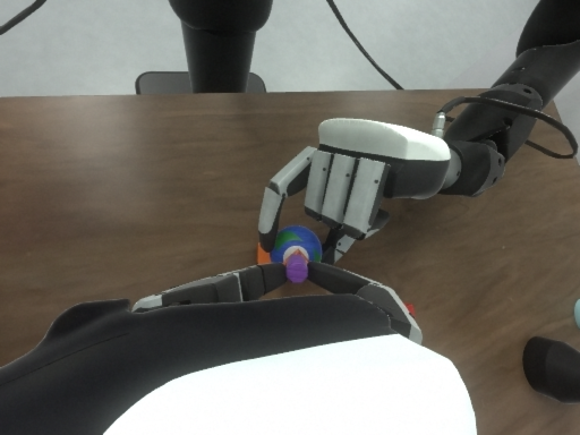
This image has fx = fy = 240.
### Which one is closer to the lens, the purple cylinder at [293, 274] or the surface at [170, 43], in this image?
The purple cylinder at [293, 274] sits closer.

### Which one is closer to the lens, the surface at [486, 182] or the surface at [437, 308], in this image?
The surface at [486, 182] sits closer.

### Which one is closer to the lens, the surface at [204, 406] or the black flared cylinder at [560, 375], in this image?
The surface at [204, 406] sits closer.

